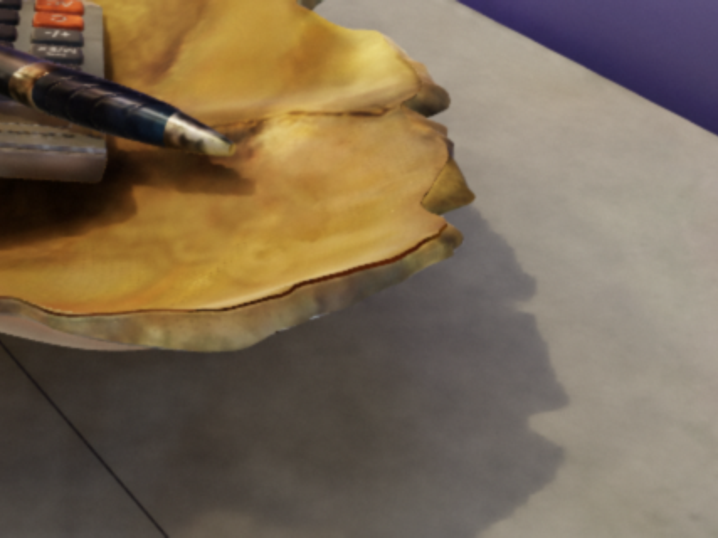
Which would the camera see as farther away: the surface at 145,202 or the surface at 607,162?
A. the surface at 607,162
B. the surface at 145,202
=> A
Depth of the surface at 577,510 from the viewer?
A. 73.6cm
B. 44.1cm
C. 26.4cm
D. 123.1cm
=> C
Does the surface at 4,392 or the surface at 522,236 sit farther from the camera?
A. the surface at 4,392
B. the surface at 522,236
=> B
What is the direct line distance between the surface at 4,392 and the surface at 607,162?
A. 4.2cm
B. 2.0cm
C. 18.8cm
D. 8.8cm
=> C
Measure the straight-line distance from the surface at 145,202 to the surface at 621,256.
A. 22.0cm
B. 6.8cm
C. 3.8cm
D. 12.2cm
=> D
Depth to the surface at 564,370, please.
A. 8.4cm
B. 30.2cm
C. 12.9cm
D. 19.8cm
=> B
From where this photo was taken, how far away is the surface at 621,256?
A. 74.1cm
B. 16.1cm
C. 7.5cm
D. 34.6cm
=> D
